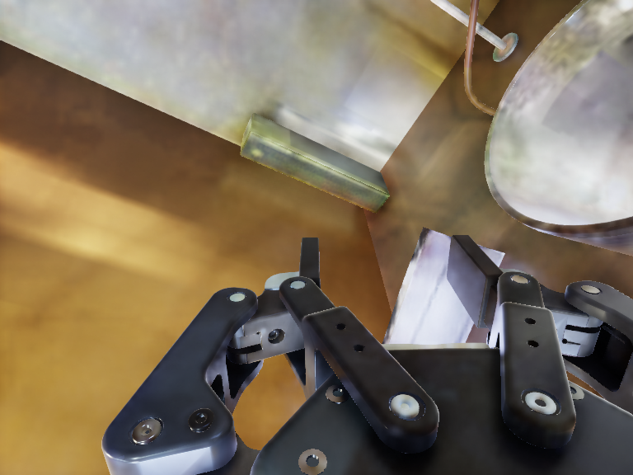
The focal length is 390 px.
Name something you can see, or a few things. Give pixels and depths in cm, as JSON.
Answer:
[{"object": "thin whitish rod", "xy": [508, 48], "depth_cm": 25.1}, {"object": "long thin box", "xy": [362, 185], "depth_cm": 32.0}, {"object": "cord", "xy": [471, 35], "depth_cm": 20.7}]

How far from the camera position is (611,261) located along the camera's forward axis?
153 millimetres

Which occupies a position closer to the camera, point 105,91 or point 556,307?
point 556,307

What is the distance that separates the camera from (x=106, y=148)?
0.822 feet

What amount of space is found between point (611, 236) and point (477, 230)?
0.145 meters

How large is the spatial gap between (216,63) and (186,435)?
286mm

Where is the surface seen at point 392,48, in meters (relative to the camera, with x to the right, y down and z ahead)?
(0.058, -0.144, 0.300)

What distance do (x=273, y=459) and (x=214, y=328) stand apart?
0.134 feet

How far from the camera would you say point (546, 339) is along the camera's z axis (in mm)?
90

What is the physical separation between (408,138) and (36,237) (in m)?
0.274

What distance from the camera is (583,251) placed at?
164 millimetres

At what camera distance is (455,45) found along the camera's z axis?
30.2 cm

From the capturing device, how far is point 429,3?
0.928ft

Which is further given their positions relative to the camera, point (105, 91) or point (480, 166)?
point (105, 91)

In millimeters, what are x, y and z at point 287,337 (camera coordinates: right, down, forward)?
(-9, 31, 123)

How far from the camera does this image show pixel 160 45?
0.289 meters

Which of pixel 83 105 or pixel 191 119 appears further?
pixel 191 119

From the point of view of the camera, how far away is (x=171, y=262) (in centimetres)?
20.9
